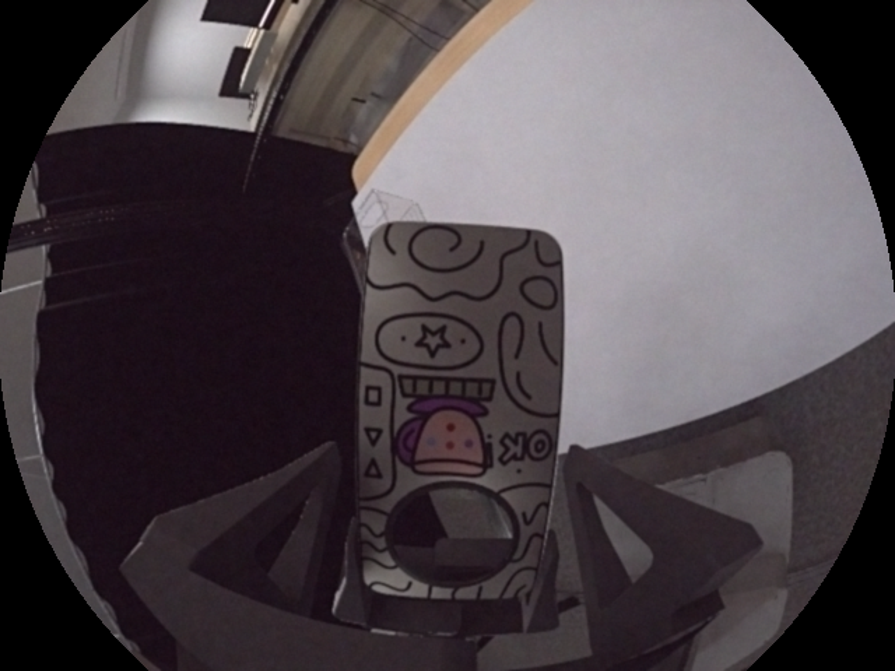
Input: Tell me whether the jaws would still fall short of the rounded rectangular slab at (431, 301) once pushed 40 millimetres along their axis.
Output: nope
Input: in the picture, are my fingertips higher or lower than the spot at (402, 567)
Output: The fingertips are higher in the picture.
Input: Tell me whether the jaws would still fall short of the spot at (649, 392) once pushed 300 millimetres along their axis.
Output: nope
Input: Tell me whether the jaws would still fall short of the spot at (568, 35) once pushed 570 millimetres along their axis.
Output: nope
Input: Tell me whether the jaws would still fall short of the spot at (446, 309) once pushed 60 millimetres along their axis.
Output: nope
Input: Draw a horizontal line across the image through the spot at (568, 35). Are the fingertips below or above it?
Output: The fingertips appear below the spot at (568, 35) in the image.
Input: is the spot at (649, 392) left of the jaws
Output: nope
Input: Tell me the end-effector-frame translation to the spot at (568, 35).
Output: In the gripper frame, the offset from the fingertips to the spot at (568, 35) is 12.6 centimetres to the right, 31.5 centimetres up and 22.9 centimetres forward.
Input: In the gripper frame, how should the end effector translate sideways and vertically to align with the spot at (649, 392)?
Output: You'd move 17.5 centimetres to the right and 4.7 centimetres down.
